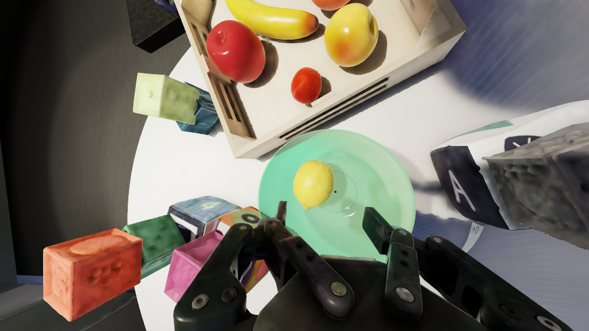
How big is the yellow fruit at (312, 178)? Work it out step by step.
Actual size: about 5.7 cm
Edge pixels: (306, 161), (321, 205)
Size in pixels = sqrt((321 - 306)^2 + (205 - 161)^2) = 46 px
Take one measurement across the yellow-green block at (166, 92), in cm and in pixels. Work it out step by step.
Actual size: about 5.3 cm
Edge pixels: (162, 118), (170, 77)
Size in pixels = sqrt((170 - 162)^2 + (118 - 77)^2) = 42 px
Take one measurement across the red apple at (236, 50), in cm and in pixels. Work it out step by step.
Actual size: about 7.1 cm
Edge pixels: (218, 69), (255, 32)
Size in pixels = sqrt((255 - 218)^2 + (69 - 32)^2) = 52 px
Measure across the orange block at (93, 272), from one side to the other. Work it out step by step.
Actual size: about 7.3 cm
Edge pixels: (83, 236), (102, 303)
Size in pixels = sqrt((102 - 83)^2 + (303 - 236)^2) = 70 px
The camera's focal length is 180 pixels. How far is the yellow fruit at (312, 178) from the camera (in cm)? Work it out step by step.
Distance from the camera = focal length * actual size / size in pixels = 180 * 5.7 / 46 = 22.3 cm
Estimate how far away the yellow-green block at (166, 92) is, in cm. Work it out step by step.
Distance from the camera = focal length * actual size / size in pixels = 180 * 5.3 / 42 = 22.7 cm
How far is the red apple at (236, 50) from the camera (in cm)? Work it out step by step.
Distance from the camera = focal length * actual size / size in pixels = 180 * 7.1 / 52 = 24.6 cm
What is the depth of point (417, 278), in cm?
7.4
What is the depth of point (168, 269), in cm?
38.2
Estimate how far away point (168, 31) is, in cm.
43.5
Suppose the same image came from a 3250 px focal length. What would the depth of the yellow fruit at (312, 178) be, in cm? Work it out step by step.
Distance from the camera = focal length * actual size / size in pixels = 3250 * 5.7 / 46 = 402.7 cm
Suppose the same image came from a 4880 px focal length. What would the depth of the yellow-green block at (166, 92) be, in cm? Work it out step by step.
Distance from the camera = focal length * actual size / size in pixels = 4880 * 5.3 / 42 = 615.8 cm
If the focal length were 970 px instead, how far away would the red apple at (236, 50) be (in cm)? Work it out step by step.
Distance from the camera = focal length * actual size / size in pixels = 970 * 7.1 / 52 = 132.4 cm
